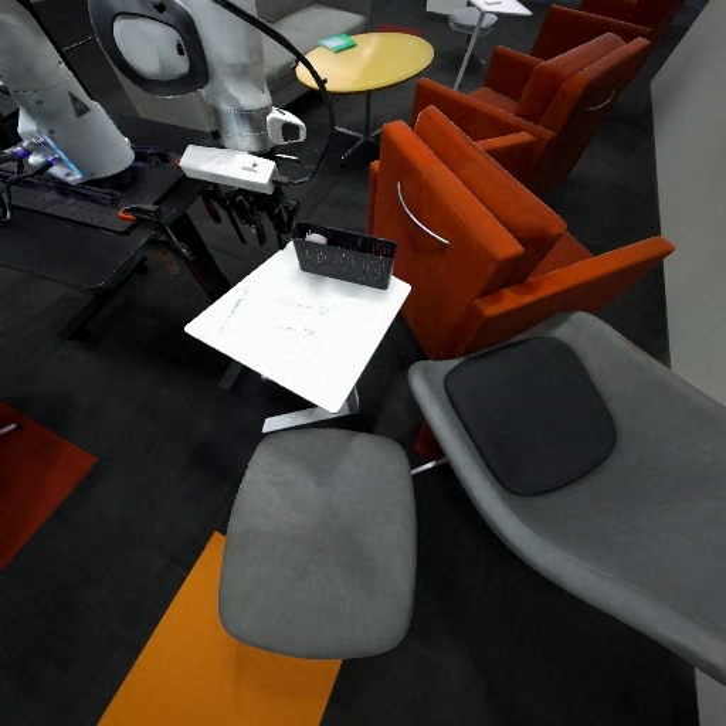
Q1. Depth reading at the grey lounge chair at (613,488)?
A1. About 0.728 m from the camera.

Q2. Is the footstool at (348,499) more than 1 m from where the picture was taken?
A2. no

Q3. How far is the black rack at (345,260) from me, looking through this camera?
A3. The black rack at (345,260) sits about 0.652 m away.

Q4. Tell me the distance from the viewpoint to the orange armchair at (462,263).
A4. 0.774 m from the camera.

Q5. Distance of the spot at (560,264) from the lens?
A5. Estimated at 1.117 m.

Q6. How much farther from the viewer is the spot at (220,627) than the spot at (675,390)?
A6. Approximately 0.155 m.

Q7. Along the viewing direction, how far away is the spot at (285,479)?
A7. It's roughly 0.741 m from the lens.

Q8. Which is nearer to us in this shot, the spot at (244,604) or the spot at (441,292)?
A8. The spot at (244,604) is nearer.

